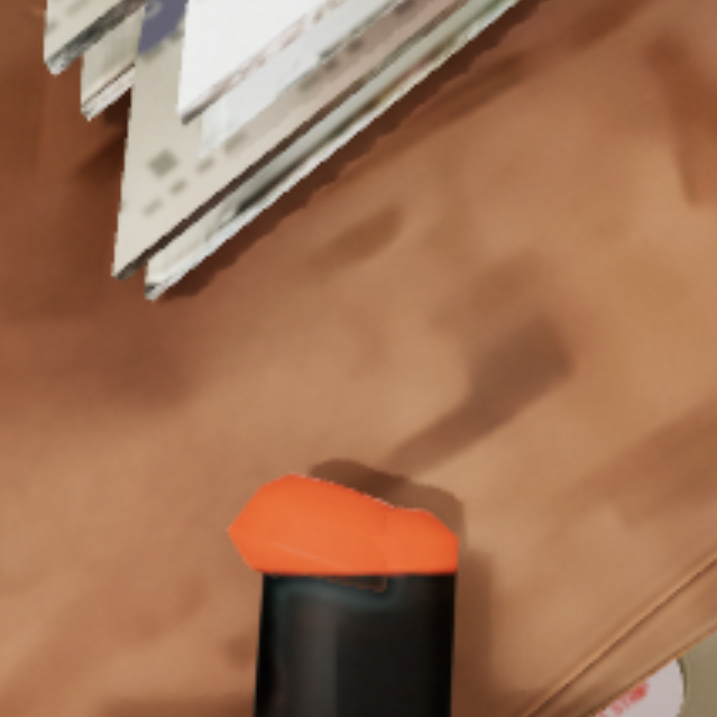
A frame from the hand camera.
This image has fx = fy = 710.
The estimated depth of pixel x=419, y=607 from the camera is 13.2 cm.
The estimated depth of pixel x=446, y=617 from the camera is 13.4 cm.
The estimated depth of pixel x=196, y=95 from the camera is 12.8 cm.
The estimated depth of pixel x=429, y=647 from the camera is 13.2 cm.
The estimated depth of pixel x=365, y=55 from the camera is 16.1 cm.
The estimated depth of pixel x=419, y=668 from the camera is 13.1 cm.
